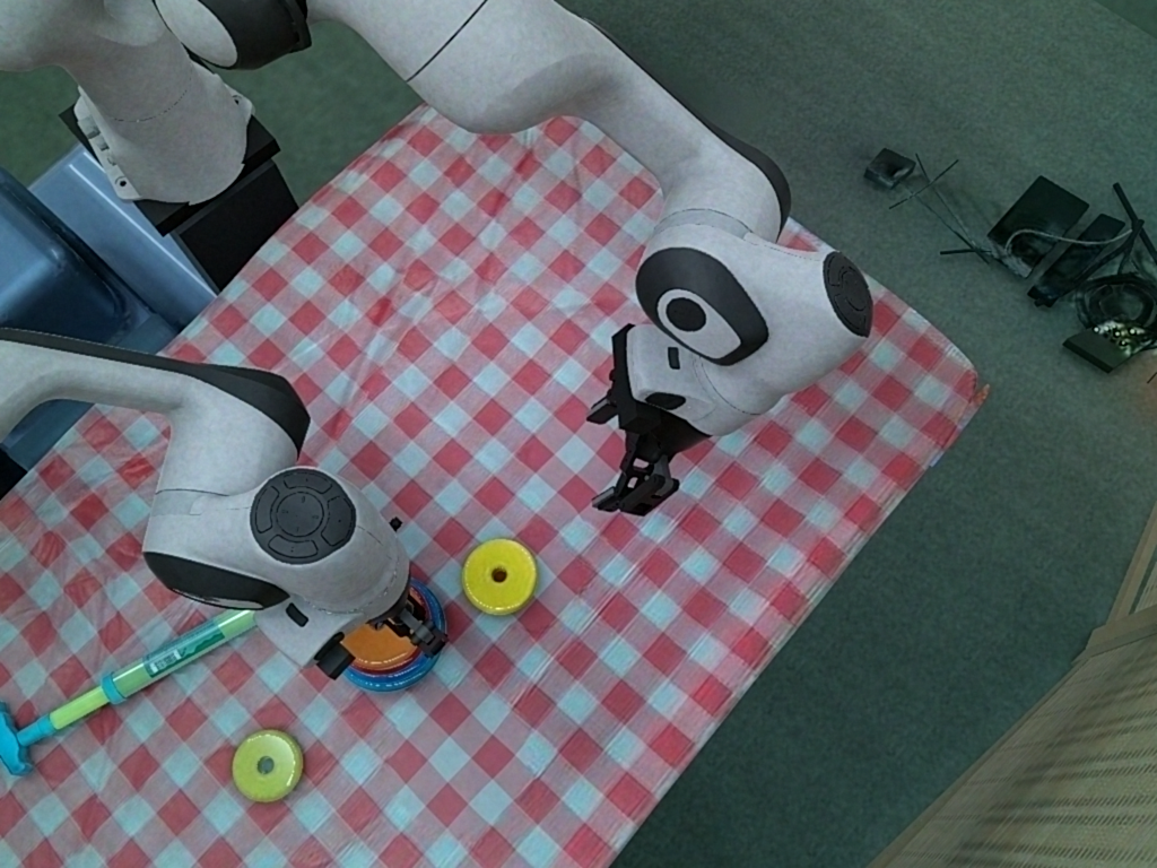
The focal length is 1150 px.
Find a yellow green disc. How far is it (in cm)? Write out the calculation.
Pixel: (270, 786)
Opposite edges: (267, 730), (267, 801)
Apparent span = 801 - 730 = 71 px
Physical span ≈ 6.6 cm
Depth = focal length * physical span / apparent span = 1150 * 6.6 / 71 = 106.9 cm
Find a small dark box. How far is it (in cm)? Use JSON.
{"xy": [886, 163], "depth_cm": 212.0}
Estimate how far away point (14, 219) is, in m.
1.297
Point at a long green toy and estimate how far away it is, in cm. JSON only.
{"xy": [209, 631], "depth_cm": 113.1}
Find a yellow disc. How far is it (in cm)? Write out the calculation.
Pixel: (479, 571)
Opposite edges: (473, 550), (526, 603)
Apparent span = sqrt((526 - 473)^2 + (603 - 550)^2) = 75 px
Physical span ≈ 7.7 cm
Depth = focal length * physical span / apparent span = 1150 * 7.7 / 75 = 118.1 cm
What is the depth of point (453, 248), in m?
1.295
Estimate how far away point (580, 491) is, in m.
1.195
